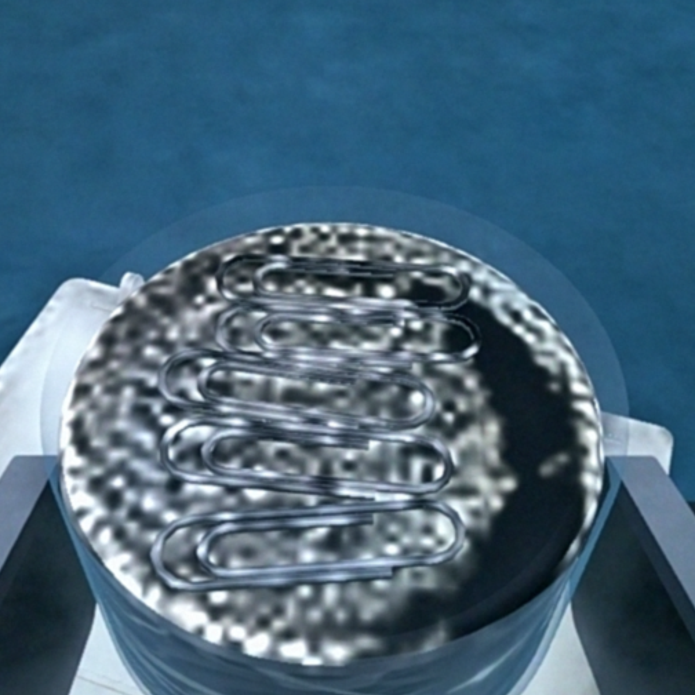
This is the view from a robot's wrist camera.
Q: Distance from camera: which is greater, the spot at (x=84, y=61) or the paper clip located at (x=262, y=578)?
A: The spot at (x=84, y=61).
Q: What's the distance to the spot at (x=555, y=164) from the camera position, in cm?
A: Approximately 26.6 centimetres.
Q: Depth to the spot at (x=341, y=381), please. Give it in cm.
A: Approximately 10.1 centimetres.
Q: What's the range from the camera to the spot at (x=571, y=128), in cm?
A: Approximately 27.6 centimetres.
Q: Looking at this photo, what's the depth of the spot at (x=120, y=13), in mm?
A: Approximately 308 millimetres.
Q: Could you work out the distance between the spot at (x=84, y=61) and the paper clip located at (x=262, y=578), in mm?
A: Approximately 242 millimetres.
